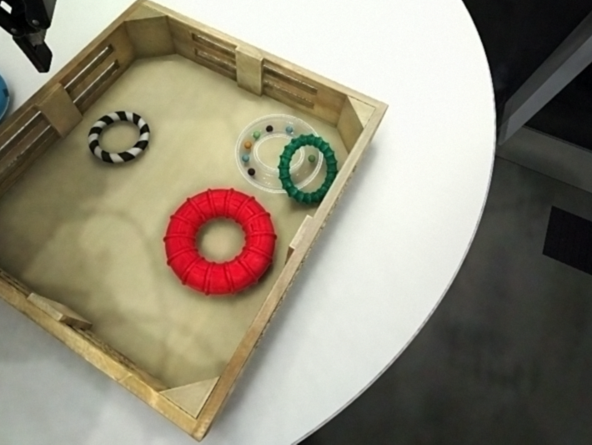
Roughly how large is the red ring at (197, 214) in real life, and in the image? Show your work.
Real span ≈ 9.2 cm
Edges: (170, 222), (272, 262)
Apparent span = √((272 − 170)² + (262 − 222)²) = 110 px
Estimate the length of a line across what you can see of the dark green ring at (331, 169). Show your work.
Real span ≈ 6.0 cm
Edges: (290, 196), (322, 140)
Apparent span = √((322 − 290)² + (196 − 140)²) = 64 px
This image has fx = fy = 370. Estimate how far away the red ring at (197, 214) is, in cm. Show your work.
Depth = focal length × real span / apparent span = 370 × 9.2 / 110 = 30.9 cm
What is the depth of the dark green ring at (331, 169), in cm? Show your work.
Depth = focal length × real span / apparent span = 370 × 6.0 / 64 = 34.7 cm
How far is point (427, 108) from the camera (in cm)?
40.3
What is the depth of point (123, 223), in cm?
34.2
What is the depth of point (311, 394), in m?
0.287
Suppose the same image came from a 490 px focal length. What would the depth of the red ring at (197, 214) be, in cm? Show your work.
Depth = focal length × real span / apparent span = 490 × 9.2 / 110 = 41.0 cm
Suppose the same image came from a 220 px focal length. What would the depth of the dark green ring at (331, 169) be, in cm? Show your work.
Depth = focal length × real span / apparent span = 220 × 6.0 / 64 = 20.6 cm
